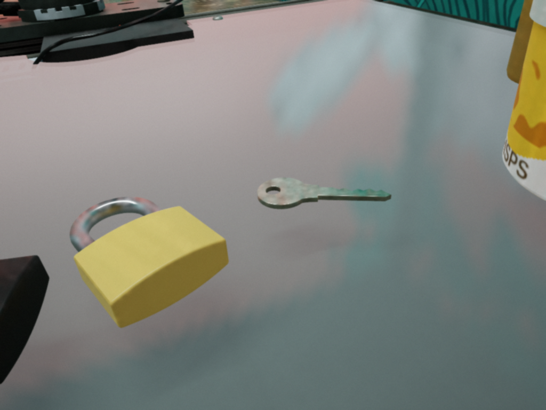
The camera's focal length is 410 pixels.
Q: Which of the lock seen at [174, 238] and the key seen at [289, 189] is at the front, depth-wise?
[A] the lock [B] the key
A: A
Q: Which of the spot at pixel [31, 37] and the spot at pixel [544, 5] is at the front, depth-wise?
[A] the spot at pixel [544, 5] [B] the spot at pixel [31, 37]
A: A
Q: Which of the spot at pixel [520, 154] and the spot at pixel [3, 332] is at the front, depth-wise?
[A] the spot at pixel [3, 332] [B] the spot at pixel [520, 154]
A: A
